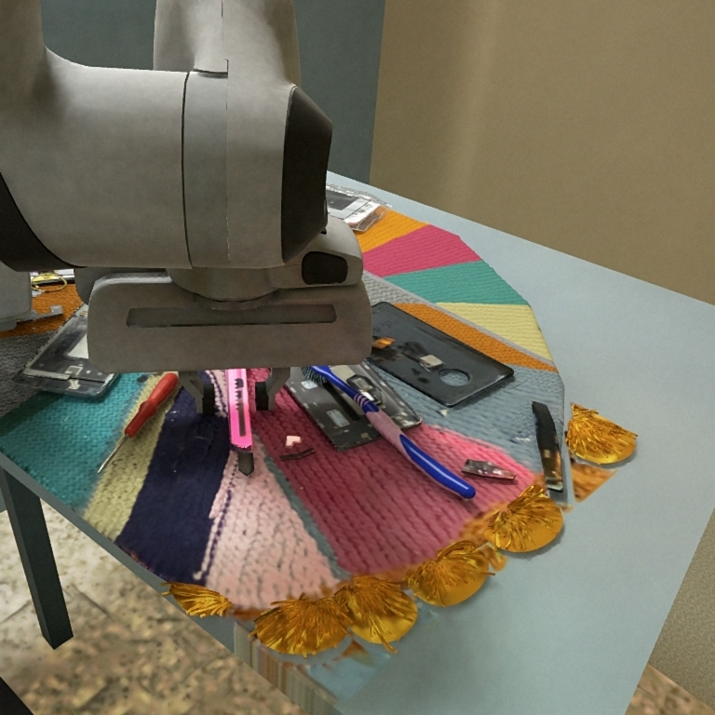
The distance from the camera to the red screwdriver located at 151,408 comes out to 543 mm.
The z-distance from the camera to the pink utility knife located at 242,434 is 531 mm.
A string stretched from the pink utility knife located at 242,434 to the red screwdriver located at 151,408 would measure 74 mm.
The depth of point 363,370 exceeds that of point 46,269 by 257 mm.
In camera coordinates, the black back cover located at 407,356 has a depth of 641 mm.
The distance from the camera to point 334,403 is 574 mm.
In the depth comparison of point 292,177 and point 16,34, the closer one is point 16,34.
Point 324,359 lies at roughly 529 mm from the camera.
